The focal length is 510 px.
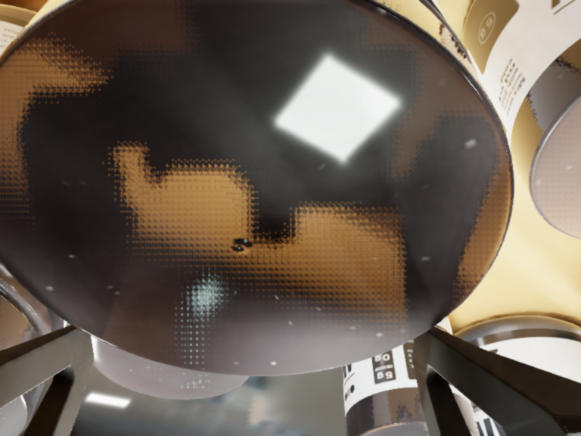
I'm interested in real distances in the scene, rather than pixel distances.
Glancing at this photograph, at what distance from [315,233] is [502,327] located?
0.36 m

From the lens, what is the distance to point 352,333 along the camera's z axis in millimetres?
145

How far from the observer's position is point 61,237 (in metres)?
0.12

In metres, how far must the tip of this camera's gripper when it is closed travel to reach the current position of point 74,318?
0.05

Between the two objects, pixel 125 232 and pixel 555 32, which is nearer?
pixel 125 232

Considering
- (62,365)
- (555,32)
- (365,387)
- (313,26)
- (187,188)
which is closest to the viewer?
(313,26)

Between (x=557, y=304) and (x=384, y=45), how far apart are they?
41.2 cm

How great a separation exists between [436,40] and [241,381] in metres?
0.25

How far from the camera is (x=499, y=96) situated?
0.22 meters

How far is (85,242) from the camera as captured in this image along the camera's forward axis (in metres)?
0.12

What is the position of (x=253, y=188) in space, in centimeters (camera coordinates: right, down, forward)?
(-0.8, -0.6, 10.8)

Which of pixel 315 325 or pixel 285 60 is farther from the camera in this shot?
pixel 315 325

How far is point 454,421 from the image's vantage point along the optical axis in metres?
0.14

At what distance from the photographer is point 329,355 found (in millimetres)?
154

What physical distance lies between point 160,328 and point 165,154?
0.205 ft

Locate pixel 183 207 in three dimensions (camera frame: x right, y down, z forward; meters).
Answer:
(-0.024, -0.002, 0.112)

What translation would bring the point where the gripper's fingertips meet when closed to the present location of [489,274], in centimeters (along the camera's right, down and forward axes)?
(16.8, 0.6, 24.4)

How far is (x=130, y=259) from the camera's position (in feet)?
0.41

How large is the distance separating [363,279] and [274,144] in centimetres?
4.6

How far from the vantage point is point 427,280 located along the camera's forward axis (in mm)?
129

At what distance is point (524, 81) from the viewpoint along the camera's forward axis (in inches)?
7.72

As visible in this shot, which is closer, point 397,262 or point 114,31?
point 114,31

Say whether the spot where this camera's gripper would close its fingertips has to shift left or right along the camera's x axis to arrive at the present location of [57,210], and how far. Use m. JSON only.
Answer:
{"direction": "left", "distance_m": 0.040}

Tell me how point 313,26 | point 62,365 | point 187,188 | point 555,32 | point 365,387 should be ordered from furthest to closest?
point 365,387
point 555,32
point 62,365
point 187,188
point 313,26

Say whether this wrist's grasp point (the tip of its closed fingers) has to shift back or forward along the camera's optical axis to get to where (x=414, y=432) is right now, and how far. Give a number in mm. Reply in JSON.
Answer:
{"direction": "forward", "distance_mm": 179}

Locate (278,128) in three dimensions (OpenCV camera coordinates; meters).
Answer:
(-0.002, -0.017, 0.098)

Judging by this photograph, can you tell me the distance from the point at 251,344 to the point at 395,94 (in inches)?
3.46
